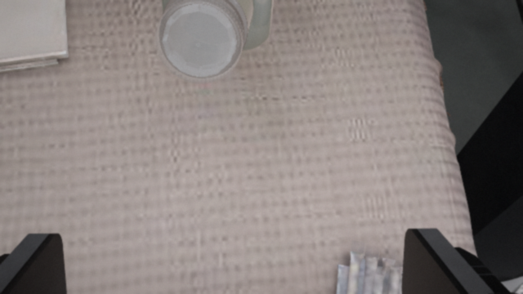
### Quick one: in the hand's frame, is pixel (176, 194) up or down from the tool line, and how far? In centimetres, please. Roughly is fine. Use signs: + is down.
8

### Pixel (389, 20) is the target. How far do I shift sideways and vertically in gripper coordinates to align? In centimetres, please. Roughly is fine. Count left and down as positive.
-14, -5

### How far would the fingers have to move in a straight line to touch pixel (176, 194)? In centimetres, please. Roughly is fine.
30

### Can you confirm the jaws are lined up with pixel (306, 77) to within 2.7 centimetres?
no

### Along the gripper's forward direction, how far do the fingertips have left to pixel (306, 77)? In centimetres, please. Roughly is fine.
35

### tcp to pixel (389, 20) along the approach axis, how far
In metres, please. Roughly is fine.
0.39

